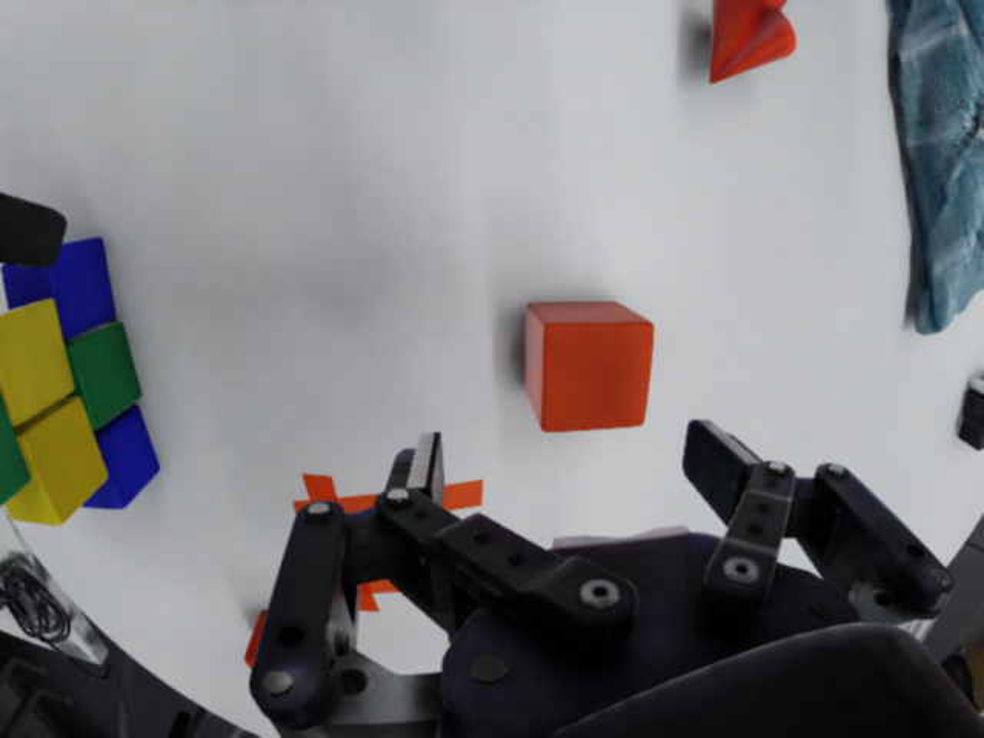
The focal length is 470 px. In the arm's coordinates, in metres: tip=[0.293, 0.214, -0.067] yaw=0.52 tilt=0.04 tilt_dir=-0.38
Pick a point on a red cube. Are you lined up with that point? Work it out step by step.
Red cube: pixel (586, 386)
Where the gripper would land: (546, 399)
Gap right in the image ≈ 0.017 m
Gap up in the image ≈ 0.005 m
Image right, in the arm's axes = (cos(yaw), sin(yaw)) = (cos(0.52), sin(0.52)) = (0.868, 0.497)
Image up, in the arm's axes = (-sin(yaw), cos(yaw)) = (-0.497, 0.868)
Move = gap right * image right + gap up * image up = 0.017 * (0.868, 0.497) + 0.005 * (-0.497, 0.868) = (0.012, 0.013) m
Goal = tip + move = (0.293, 0.214) + (0.012, 0.013) = (0.305, 0.227) m
Length of the move = sqrt(0.012^2 + 0.013^2) = 0.018 m
Lined up (within 0.02 m)? 0.018 < 0.02, so yes
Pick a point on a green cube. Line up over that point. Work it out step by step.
Green cube: pixel (113, 394)
Where the gripper would land: (546, 399)
Gap right in the image ≈ -0.235 m
Gap up in the image ≈ 0.003 m
Image right, in the arm's axes = (cos(yaw), sin(yaw)) = (cos(0.52), sin(0.52)) = (0.868, 0.497)
Image up, in the arm's axes = (-sin(yaw), cos(yaw)) = (-0.497, 0.868)
Move = gap right * image right + gap up * image up = -0.235 * (0.868, 0.497) + 0.003 * (-0.497, 0.868) = (-0.205, -0.114) m
Goal = tip + move = (0.293, 0.214) + (-0.205, -0.114) = (0.088, 0.100) m
Length of the move = sqrt((-0.205)^2 + (-0.114)^2) = 0.235 m
Already lined up (within 0.02 m)? 0.235 >= 0.02, so no
